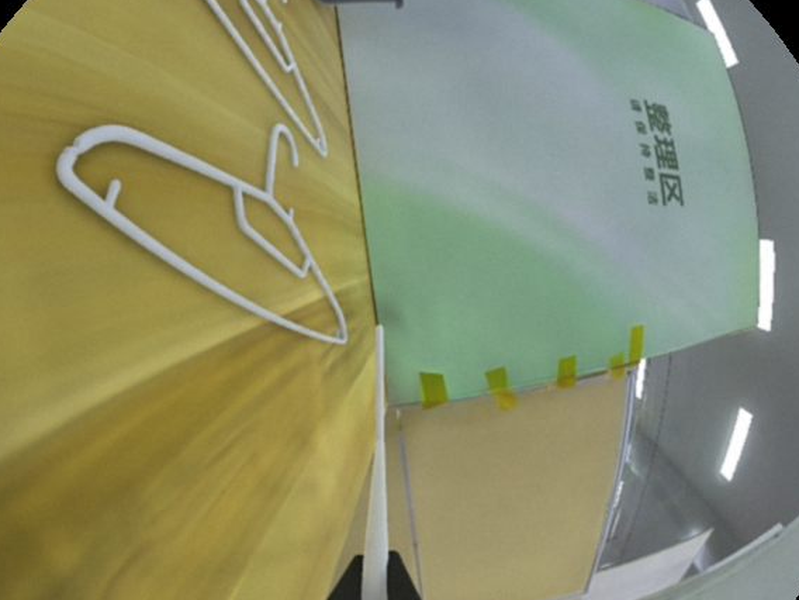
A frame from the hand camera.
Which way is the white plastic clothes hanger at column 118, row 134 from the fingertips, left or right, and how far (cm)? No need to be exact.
Close to 12 cm to the left.
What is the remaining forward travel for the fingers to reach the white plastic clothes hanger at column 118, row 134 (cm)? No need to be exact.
4 cm from the fingertips.
